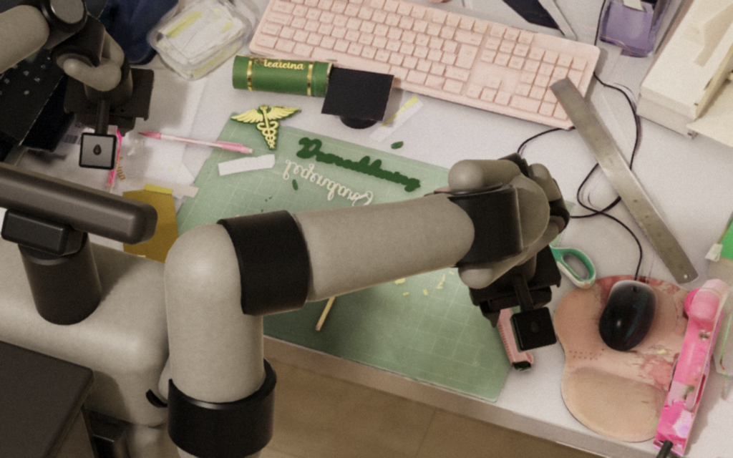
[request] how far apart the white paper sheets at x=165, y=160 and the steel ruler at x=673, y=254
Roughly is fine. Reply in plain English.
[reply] Around 0.6 meters, point to point.
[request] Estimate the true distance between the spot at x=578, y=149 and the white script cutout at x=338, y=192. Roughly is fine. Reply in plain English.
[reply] I get 0.3 meters.
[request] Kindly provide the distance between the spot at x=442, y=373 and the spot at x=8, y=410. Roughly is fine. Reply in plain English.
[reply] It comes to 0.7 meters.
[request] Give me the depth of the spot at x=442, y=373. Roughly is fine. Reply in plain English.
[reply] Roughly 2.3 meters.
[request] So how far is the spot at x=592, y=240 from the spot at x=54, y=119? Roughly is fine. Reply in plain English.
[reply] Around 0.7 meters.
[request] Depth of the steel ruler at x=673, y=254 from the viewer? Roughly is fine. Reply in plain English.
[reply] The camera is 2.4 meters from the steel ruler at x=673, y=254.
